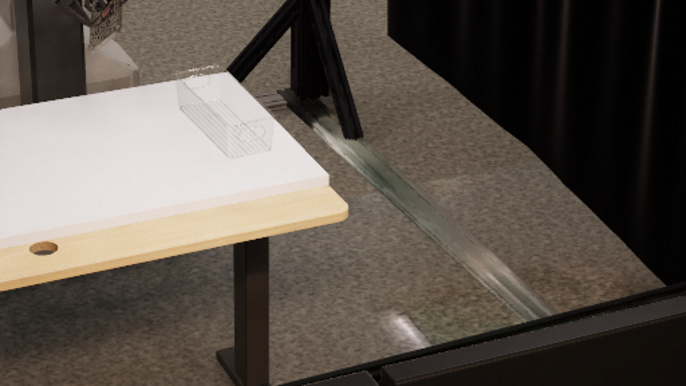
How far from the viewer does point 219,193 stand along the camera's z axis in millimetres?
3472

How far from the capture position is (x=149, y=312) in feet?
13.77

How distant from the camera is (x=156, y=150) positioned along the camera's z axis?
3.62 meters

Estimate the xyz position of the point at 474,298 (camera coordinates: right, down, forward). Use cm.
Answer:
(29.2, 23.3, 427.6)

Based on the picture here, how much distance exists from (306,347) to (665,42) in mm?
1005

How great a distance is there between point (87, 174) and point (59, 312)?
0.74m

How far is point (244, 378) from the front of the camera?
3898 millimetres

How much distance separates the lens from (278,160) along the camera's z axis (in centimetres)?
359.1

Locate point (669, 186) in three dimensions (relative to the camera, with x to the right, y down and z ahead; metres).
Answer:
(0.716, -0.013, 4.243)

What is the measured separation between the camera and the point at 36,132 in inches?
144.72

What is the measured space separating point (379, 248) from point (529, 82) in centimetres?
69.1

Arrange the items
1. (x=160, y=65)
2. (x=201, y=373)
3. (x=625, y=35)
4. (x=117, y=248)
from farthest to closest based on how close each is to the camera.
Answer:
(x=160, y=65), (x=625, y=35), (x=201, y=373), (x=117, y=248)

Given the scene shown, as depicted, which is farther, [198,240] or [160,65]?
[160,65]

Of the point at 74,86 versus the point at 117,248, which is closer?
the point at 117,248

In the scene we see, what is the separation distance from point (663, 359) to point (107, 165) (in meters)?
1.57

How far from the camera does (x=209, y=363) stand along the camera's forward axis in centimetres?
402.5

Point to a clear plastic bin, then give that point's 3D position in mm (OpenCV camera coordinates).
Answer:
(237, 118), at (-204, -144, 3741)

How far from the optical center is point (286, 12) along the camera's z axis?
4.99 metres
